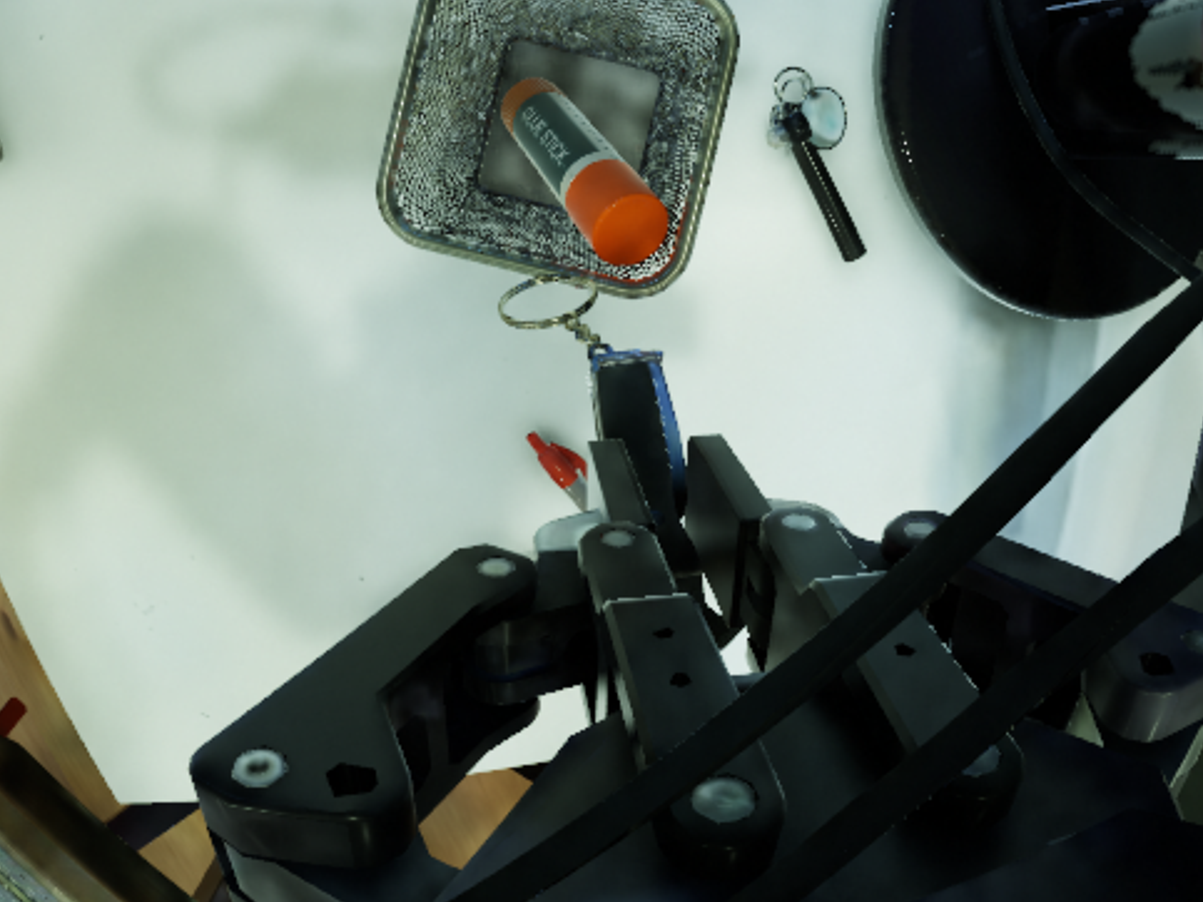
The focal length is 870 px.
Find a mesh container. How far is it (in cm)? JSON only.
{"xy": [581, 75], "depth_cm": 35.4}
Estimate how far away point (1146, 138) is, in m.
0.247
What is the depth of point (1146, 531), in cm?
35.8
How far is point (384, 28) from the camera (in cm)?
36.2
